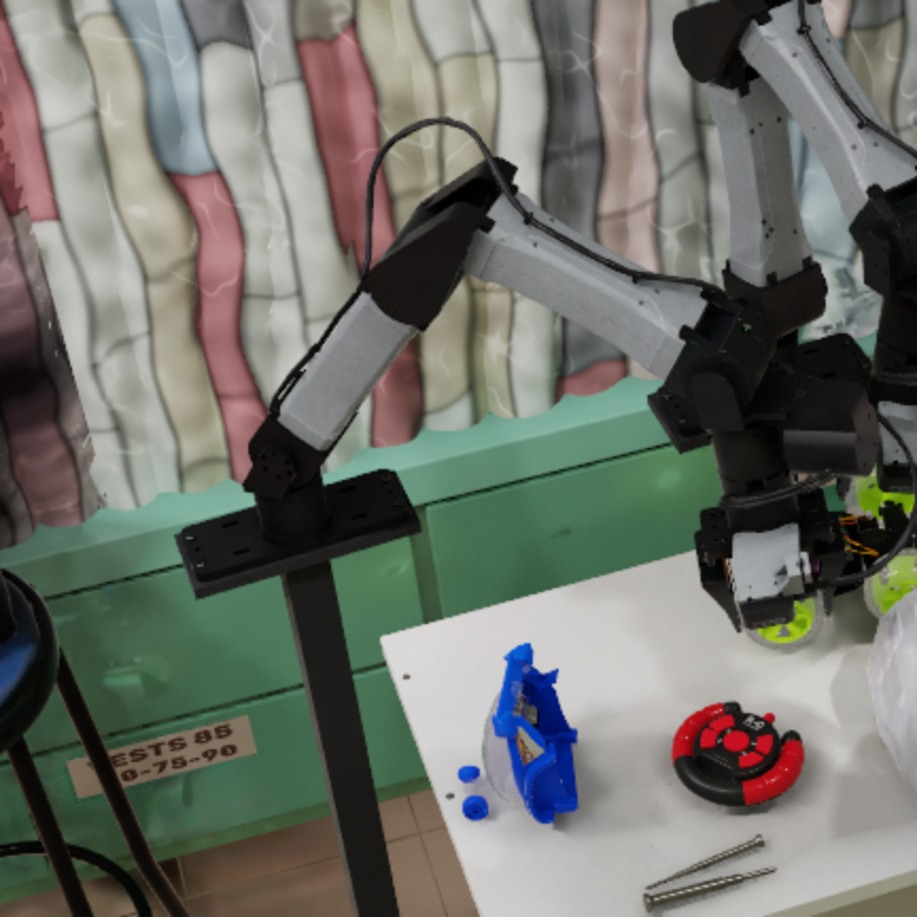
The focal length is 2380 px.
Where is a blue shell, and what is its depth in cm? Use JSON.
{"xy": [542, 780], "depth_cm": 181.2}
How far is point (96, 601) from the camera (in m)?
2.830
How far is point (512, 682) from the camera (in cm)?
179.6
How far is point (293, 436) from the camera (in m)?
2.016
